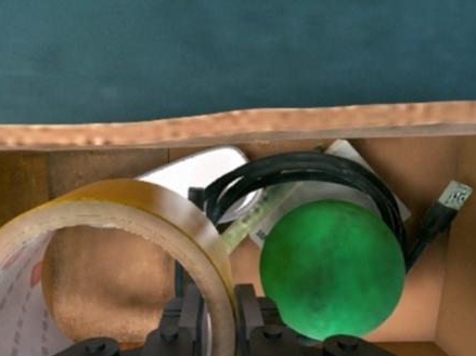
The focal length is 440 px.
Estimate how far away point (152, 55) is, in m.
0.23
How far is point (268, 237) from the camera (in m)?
0.20
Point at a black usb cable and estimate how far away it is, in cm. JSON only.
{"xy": [378, 187], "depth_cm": 21.7}
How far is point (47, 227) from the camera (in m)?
0.13
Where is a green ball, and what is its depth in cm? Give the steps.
Location: (332, 260)
Edges: (260, 275), (404, 263)
Apparent size = √((404 - 260)² + (275 - 263)²) = 144 px
True size ≈ 5.9 cm
Depth = focal length · true size / apparent size = 440 · 5.9 / 144 = 18.0 cm
